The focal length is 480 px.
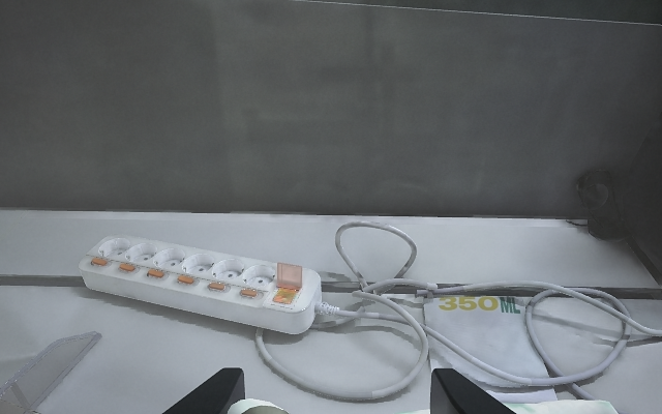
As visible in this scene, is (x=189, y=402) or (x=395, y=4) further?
(x=395, y=4)

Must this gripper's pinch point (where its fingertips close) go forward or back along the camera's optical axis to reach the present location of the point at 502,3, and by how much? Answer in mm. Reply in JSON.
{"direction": "forward", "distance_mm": 486}

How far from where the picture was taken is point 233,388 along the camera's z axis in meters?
0.09

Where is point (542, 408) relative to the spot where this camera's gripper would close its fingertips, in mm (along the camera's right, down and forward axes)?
(48, 8, 10)

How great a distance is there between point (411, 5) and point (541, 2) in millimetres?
157

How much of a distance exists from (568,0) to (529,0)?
0.154 feet

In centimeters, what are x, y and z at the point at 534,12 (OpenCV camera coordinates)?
(25.0, -23.9, 58.9)

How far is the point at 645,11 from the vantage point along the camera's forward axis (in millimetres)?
583

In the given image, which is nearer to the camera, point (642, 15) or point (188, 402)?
point (188, 402)

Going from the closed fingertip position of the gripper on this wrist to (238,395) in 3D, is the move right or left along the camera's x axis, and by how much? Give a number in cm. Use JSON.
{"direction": "left", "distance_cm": 1.7}

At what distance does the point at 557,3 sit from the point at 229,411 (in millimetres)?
644

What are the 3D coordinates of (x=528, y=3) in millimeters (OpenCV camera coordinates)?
(240, -248, 582)

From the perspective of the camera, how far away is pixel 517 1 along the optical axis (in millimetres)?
581

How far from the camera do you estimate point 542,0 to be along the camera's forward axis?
58.0 cm

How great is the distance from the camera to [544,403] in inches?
4.34

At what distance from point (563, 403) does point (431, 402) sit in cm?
3.6

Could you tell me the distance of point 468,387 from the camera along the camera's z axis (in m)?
0.09

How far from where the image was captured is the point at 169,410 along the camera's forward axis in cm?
7.6

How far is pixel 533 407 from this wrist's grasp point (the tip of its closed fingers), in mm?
48

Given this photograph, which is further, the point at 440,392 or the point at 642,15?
the point at 642,15

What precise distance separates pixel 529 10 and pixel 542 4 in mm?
16

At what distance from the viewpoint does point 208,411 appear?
0.08 m

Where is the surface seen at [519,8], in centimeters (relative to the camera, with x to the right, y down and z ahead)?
(23.2, -24.3, 58.6)

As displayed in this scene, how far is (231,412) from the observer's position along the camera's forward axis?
81 mm

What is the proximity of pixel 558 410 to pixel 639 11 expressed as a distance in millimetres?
644
